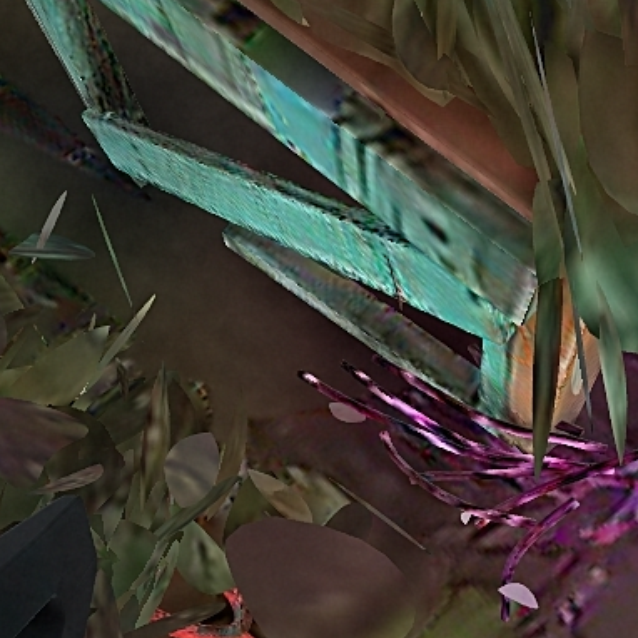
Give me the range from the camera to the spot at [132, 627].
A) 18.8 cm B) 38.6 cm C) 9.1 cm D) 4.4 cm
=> B
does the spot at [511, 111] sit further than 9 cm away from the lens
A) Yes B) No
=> A
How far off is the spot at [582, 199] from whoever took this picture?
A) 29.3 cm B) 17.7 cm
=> B
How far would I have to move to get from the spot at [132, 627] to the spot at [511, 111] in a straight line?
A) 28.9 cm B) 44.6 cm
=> A
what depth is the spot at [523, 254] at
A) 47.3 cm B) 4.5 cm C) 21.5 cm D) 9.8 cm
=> C
